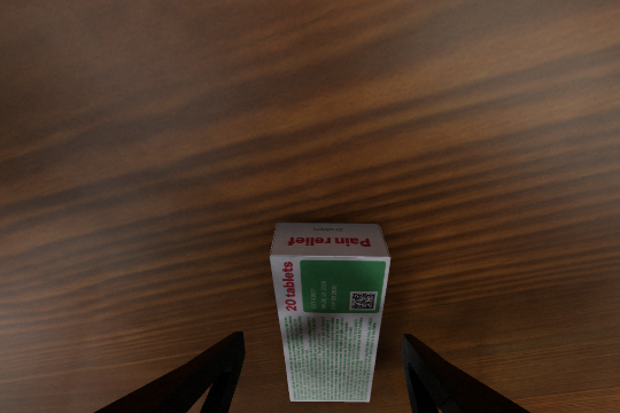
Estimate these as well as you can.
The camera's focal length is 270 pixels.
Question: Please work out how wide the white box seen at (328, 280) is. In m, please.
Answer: 0.049 meters

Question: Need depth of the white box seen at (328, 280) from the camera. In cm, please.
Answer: 11.7 centimeters

